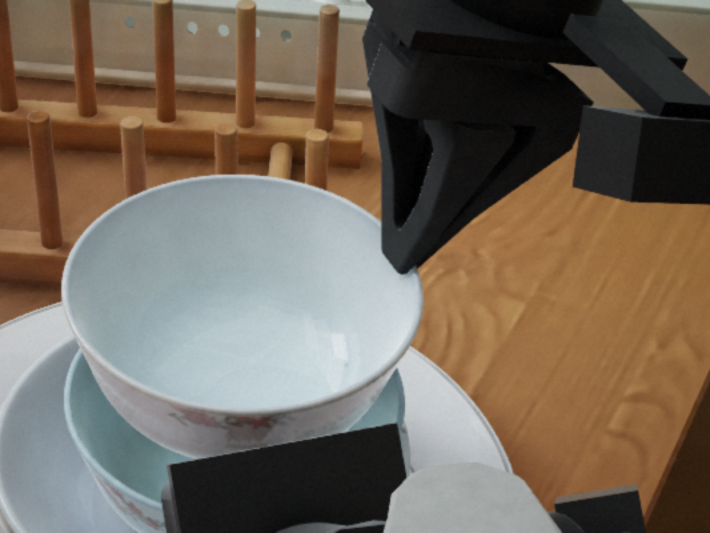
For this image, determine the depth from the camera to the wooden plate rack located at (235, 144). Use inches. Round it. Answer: 27 in.
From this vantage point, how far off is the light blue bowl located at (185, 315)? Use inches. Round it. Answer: 23 in.
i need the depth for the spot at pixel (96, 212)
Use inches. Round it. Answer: 30 in.
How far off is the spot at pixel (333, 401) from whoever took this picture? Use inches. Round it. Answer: 19 in.
